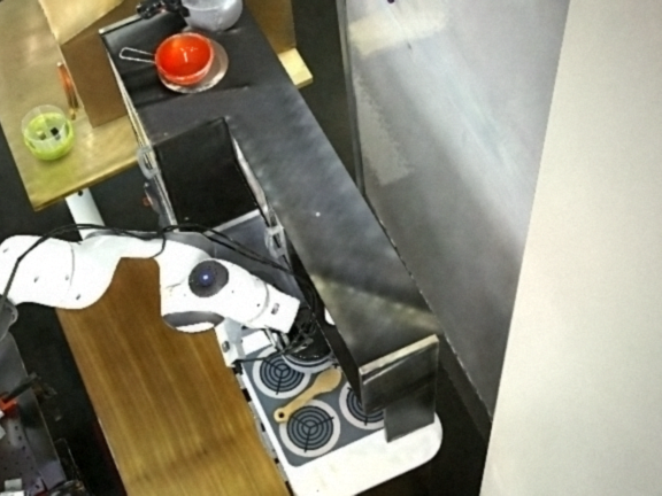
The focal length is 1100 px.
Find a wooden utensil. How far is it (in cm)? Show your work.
Position in the image: (328, 376)
Edge pixels: (274, 417), (340, 371)
Span in pixels = √((340 - 274)² + (417 - 371)²) = 80 px
Real span ≈ 15.9 cm
Distance from the camera = focal length · real span / span in pixels = 1100 · 15.9 / 80 = 218.6 cm
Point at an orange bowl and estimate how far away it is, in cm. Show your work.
Position in the image: (177, 51)
Edge pixels: (155, 57), (213, 57)
Span in pixels = 213 - 155 = 58 px
Real span ≈ 11.2 cm
Distance from the camera = focal length · real span / span in pixels = 1100 · 11.2 / 58 = 212.4 cm
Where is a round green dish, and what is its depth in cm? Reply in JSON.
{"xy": [64, 147], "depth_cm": 273.0}
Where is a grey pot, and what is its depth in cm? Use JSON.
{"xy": [314, 369], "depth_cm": 215.7}
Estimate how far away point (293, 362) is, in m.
2.143
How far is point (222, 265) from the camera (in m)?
1.860
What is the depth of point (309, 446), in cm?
211.2
